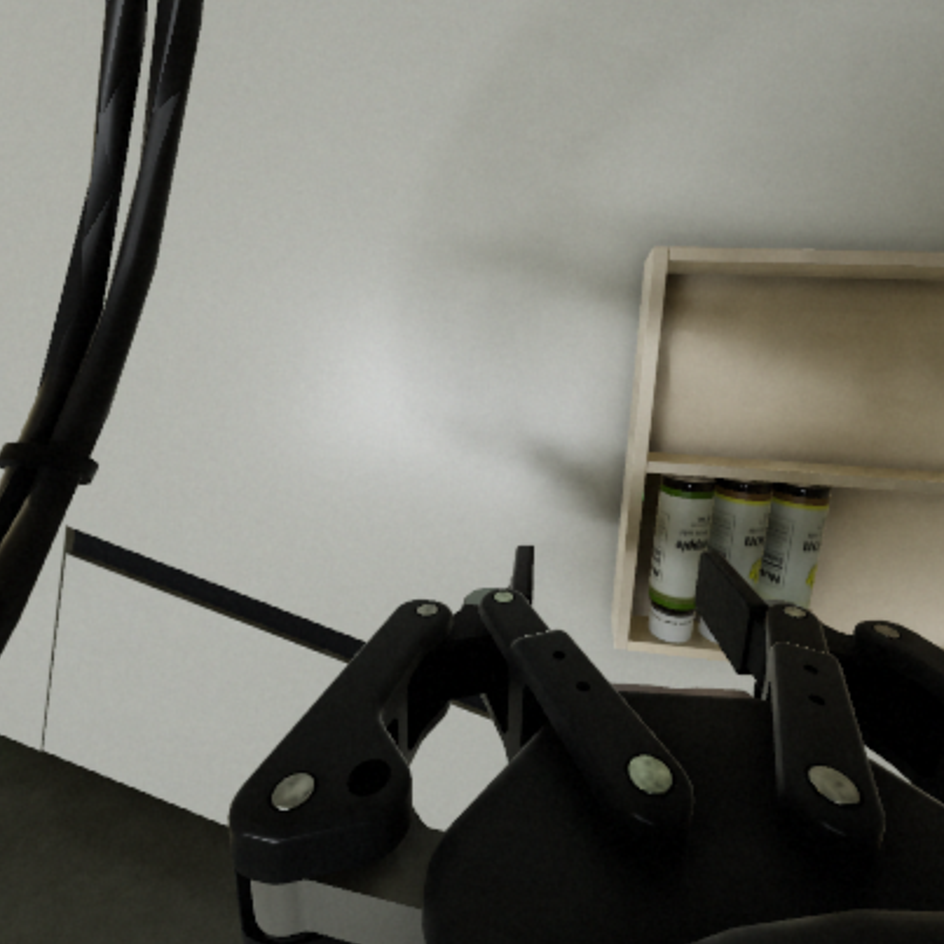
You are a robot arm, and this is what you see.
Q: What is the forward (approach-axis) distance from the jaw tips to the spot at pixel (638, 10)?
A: 0.068 m
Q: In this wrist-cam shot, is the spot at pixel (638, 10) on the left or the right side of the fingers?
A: right
